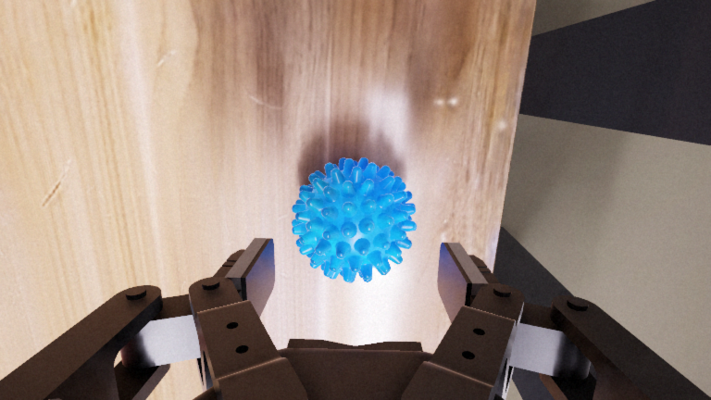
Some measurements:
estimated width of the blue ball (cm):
6.4
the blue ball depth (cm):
17.9
